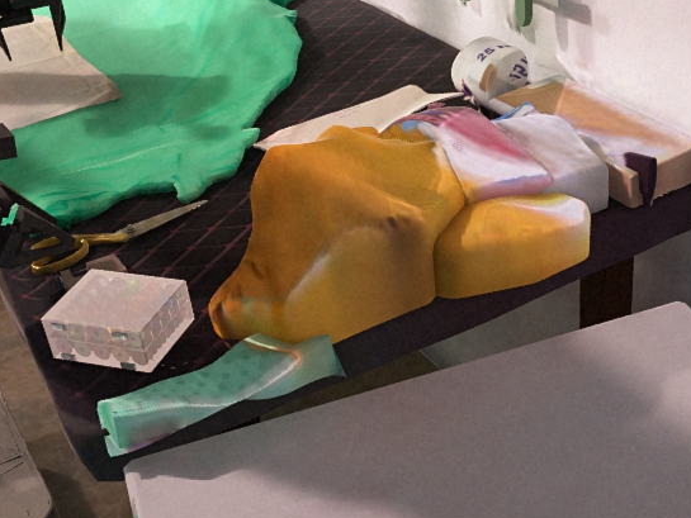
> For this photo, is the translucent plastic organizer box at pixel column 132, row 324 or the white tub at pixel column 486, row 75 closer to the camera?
the translucent plastic organizer box
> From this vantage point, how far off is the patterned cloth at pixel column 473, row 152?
1.25 m
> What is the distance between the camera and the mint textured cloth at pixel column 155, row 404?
1.03 m
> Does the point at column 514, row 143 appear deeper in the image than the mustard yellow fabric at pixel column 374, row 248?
yes
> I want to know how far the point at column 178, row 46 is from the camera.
1.92 m
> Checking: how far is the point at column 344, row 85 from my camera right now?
1.70 m
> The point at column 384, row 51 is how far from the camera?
1.81 m
